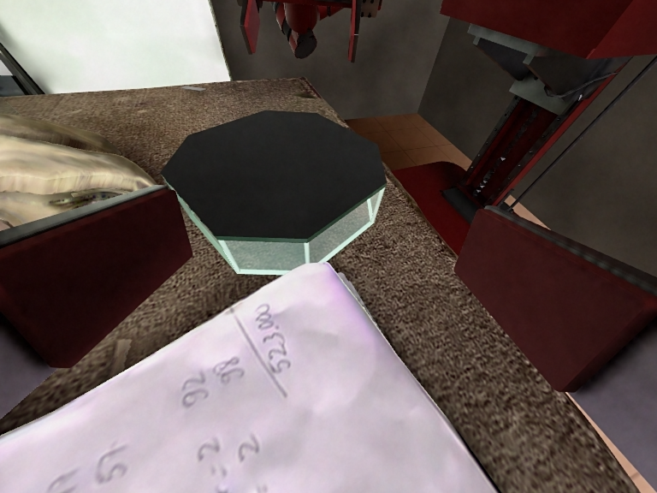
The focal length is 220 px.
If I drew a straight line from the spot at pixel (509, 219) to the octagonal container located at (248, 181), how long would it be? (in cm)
13.3
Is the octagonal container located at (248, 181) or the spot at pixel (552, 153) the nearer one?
octagonal container located at (248, 181)
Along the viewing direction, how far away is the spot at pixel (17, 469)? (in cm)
8.1
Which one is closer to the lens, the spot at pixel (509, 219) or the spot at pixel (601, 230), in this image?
spot at pixel (509, 219)
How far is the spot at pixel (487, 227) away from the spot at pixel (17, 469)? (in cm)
18.4
